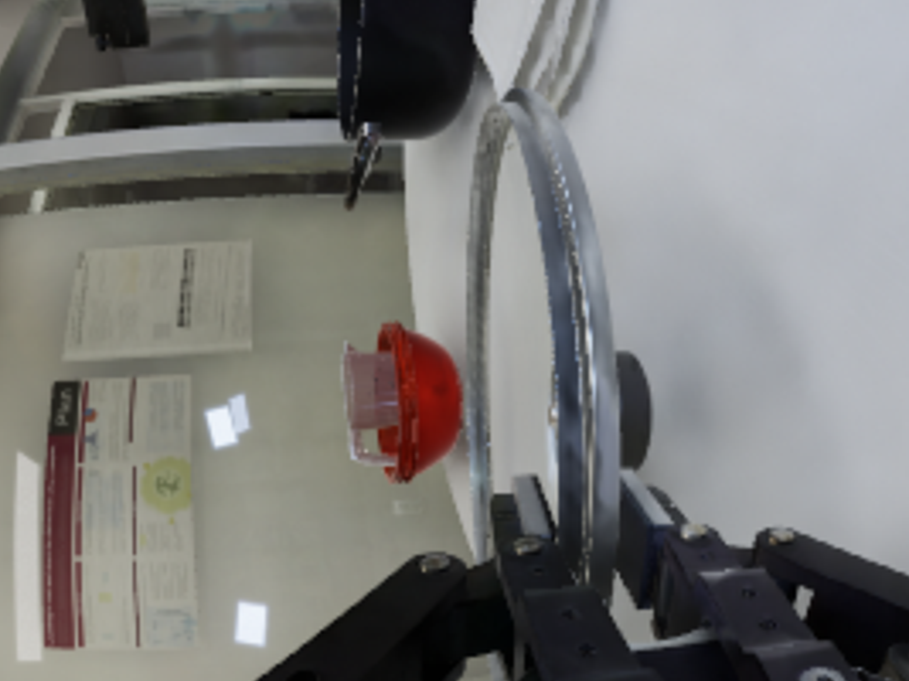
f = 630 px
- Please tell me if, in the camera image, the end effector must shift up or down to be aimed at the black pot @ column 386, row 32.
A) down
B) up
- B
- Is the gripper currently to the right of the black pot @ column 386, row 32, so that it must move left?
A) No
B) Yes
- B
- Left/right offset of the red bowl @ column 444, row 376 with respect to the end effector?
A) left: 1.2 inches
B) right: 1.2 inches
- A
- Looking down the gripper's axis, how far ahead of the tips is the red bowl @ column 444, row 376?
A) 16.3 inches
B) 7.4 inches
- A
- What is the projected distance from the fingertips to the black pot @ column 386, row 32 along the approach direction?
A) 8.7 inches
B) 12.8 inches
- B
